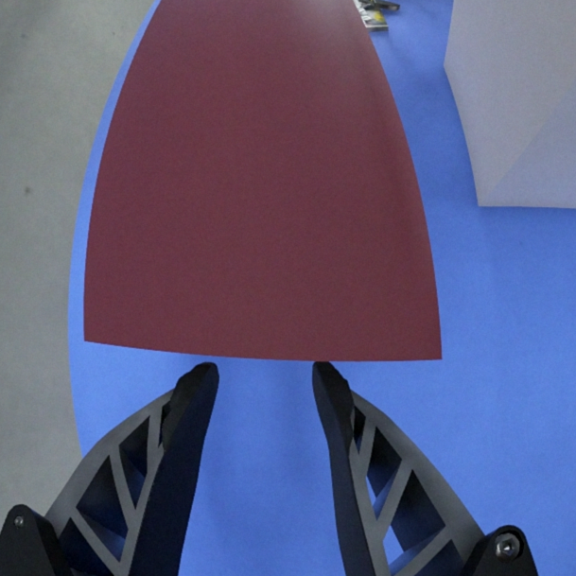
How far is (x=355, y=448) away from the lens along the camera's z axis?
0.052 metres

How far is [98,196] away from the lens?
7.5 cm

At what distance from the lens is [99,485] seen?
4.2 centimetres

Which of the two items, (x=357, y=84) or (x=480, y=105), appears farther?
(x=480, y=105)

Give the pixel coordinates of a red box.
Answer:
[291,253]

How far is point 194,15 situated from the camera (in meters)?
0.079

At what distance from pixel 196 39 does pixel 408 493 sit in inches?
5.69

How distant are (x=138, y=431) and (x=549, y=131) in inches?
6.32

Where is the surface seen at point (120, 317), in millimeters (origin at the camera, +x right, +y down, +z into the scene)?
(-42, 7, 66)

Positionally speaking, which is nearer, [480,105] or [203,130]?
[203,130]

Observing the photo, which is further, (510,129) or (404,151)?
(510,129)

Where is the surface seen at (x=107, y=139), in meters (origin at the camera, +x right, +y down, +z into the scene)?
(-0.061, -0.050, 0.078)

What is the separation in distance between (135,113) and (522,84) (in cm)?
14.4

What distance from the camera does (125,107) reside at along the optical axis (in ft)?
0.257

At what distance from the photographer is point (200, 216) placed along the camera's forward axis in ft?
0.204

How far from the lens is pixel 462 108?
0.144m

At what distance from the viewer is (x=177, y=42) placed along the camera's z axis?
7.8 cm

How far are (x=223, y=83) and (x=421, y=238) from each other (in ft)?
0.216
